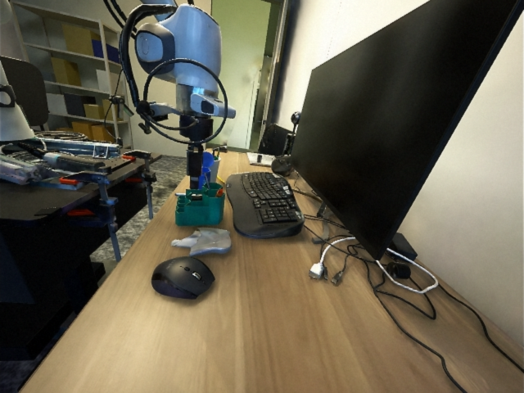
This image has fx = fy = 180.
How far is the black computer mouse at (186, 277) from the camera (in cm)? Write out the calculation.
Actual size ≈ 10.4 cm
Edges: (153, 272), (213, 281)
Apparent size = √((213 - 153)² + (281 - 272)²) = 61 px
Depth = focal length · actual size / apparent size = 180 · 10.4 / 61 = 30.7 cm
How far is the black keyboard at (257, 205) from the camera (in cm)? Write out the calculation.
Actual size ≈ 21.6 cm
Edges: (232, 209), (296, 200)
Apparent size = √((296 - 232)² + (209 - 200)²) = 65 px
Depth = focal length · actual size / apparent size = 180 · 21.6 / 65 = 59.8 cm
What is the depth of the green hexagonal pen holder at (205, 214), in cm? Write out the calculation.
Actual size ≈ 13.0 cm
Edges: (176, 204), (224, 204)
Apparent size = 224 - 176 = 48 px
Depth = focal length · actual size / apparent size = 180 · 13.0 / 48 = 48.8 cm
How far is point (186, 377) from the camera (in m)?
0.22
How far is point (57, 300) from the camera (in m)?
0.80
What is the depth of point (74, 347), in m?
0.23
